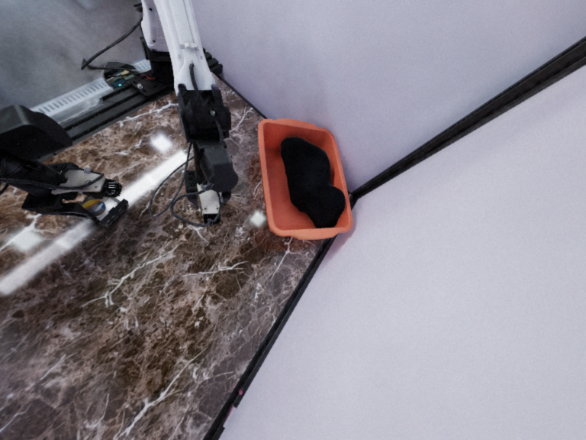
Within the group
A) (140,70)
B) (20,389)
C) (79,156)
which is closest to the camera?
(20,389)

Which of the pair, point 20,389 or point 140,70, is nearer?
point 20,389

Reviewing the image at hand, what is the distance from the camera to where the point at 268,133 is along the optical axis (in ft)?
2.223

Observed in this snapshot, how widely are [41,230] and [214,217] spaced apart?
38.2 centimetres

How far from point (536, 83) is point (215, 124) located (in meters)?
0.609

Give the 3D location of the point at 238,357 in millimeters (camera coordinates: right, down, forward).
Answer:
(-140, 352, 522)

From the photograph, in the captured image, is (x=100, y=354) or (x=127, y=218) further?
(x=127, y=218)

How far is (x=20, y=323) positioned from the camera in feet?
1.326

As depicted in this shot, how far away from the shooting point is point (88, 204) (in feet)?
1.599

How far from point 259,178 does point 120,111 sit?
43.4 cm

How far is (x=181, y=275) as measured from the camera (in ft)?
1.733

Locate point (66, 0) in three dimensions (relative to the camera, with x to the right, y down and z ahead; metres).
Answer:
(-0.692, -0.669, 0.621)

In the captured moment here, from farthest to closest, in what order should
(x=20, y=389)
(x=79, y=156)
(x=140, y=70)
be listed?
(x=140, y=70) > (x=79, y=156) > (x=20, y=389)

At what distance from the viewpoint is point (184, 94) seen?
330 millimetres

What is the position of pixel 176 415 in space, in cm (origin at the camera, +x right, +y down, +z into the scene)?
(-25.6, 42.9, 44.9)

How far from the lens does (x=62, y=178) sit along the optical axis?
39.0 centimetres

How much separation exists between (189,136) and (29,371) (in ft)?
1.789

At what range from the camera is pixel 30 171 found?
351mm

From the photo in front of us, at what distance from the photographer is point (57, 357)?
40.9 centimetres

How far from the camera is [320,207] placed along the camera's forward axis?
2.163ft

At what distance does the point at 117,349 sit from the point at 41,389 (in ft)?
0.393

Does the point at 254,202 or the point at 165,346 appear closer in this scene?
the point at 165,346

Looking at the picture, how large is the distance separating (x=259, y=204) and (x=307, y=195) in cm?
15.9
